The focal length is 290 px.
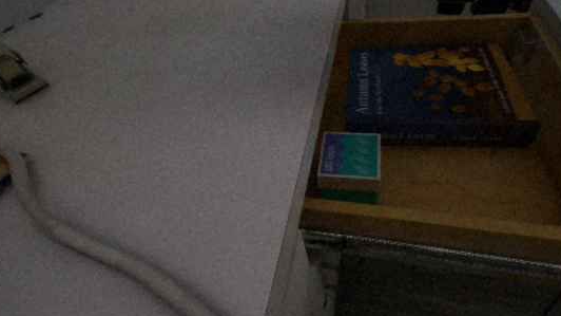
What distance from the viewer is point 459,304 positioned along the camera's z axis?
891 mm

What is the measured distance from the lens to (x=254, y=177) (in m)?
0.23

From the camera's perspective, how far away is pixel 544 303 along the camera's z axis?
85.5 cm

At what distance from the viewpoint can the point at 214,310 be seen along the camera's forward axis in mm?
173

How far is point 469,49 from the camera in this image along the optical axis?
1.542ft

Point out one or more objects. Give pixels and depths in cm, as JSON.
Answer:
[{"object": "hardcover book", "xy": [491, 109], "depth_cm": 38.3}, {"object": "power cord", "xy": [20, 181], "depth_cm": 22.6}]

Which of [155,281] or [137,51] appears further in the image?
[137,51]

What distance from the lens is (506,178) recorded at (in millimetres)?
363

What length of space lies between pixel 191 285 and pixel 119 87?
0.27 m

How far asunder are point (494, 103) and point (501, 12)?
1.541 feet

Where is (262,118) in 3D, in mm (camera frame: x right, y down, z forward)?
(-17, -36, 272)

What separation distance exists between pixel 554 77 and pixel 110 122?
0.53 metres

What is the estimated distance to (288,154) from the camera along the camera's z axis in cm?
23.9

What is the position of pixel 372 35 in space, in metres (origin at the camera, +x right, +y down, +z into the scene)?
(0.163, -0.216, 0.511)

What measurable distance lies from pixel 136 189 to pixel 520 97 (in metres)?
0.48

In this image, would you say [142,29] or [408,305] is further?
[408,305]

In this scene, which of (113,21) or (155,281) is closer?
(155,281)

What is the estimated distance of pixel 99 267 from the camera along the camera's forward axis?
0.666 ft
